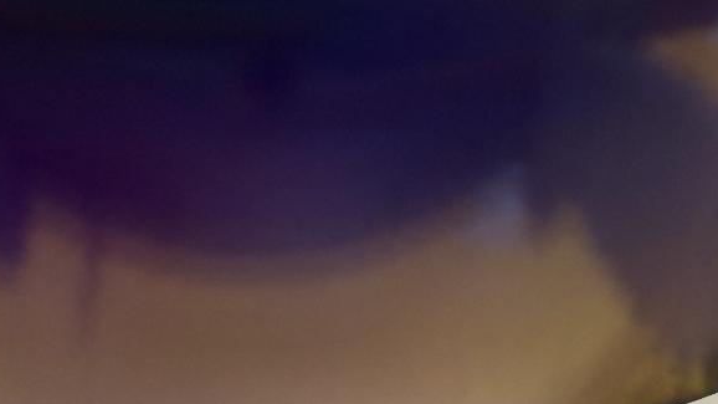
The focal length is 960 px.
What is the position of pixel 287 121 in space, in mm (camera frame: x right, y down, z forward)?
(-2, -2, 28)

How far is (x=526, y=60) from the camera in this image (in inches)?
1.13

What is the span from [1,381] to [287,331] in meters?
0.011

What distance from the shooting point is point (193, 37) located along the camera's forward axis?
0.027 m

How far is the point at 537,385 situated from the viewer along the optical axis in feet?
0.116

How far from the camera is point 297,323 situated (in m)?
0.032

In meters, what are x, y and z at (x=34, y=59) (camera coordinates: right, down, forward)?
(-0.009, -0.004, 0.028)

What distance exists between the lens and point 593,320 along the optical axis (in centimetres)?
3.5

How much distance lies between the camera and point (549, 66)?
0.095ft

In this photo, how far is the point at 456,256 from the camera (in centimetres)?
3.2

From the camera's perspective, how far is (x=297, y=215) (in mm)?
30

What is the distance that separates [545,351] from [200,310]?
0.041 feet

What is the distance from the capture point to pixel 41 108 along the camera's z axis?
1.11 inches

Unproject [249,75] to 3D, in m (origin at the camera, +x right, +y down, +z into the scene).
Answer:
(-0.003, -0.004, 0.028)
